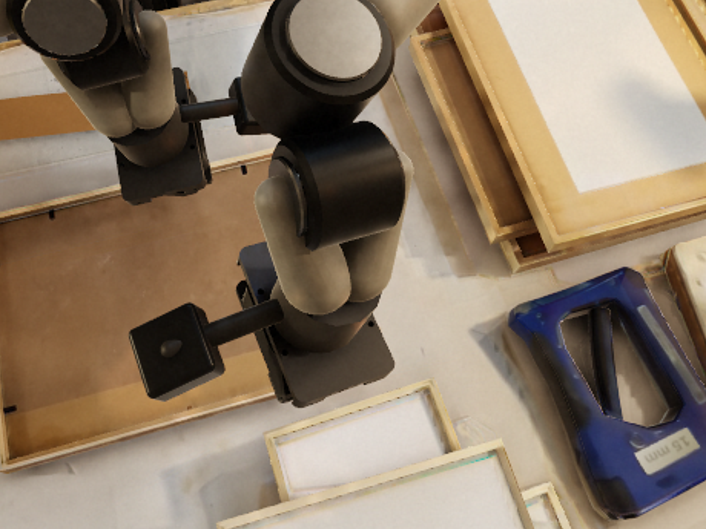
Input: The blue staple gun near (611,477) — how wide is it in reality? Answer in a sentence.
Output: The span of the blue staple gun near (611,477) from edge to edge is 0.118 m.
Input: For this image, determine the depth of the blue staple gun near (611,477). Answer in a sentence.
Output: The blue staple gun near (611,477) lies at roughly 0.590 m from the camera.
